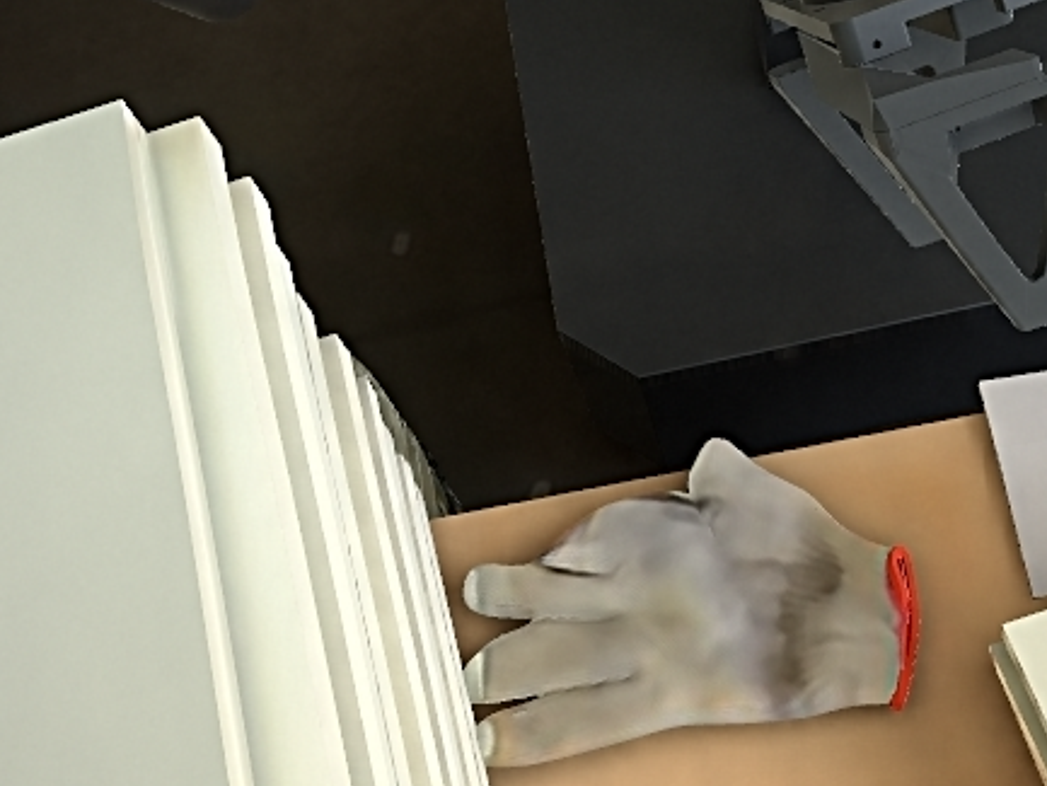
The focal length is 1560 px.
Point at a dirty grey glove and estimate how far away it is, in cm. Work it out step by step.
Position in the image: (741, 646)
Endpoints: (512, 617), (908, 559)
Apparent size = √((908 − 512)² + (617 − 559)²) = 400 px
Real size ≈ 16.2 cm
Depth = focal length × real size / apparent size = 1560 × 16.2 / 400 = 63.2 cm
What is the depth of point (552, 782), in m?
0.616
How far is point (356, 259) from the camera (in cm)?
171.1
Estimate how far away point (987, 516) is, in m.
0.643
